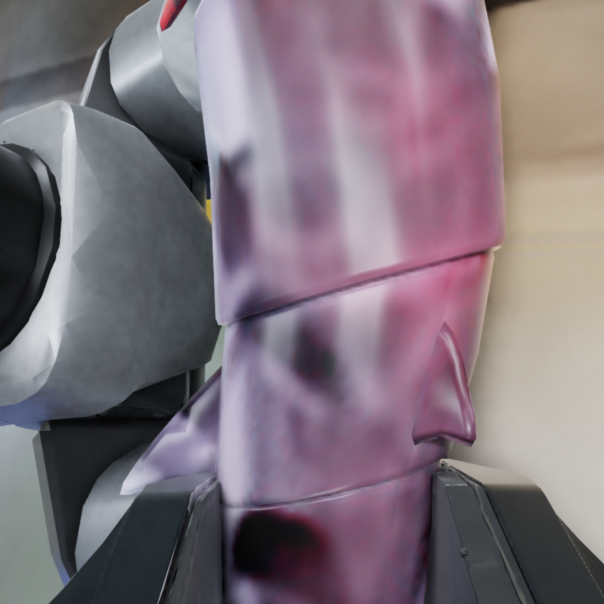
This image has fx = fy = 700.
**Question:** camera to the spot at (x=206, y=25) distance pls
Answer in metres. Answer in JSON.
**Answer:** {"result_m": 0.105}

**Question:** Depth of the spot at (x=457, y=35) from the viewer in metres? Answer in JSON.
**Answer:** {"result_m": 0.095}

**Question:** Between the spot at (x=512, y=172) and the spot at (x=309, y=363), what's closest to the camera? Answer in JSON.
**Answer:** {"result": "spot at (x=309, y=363)"}

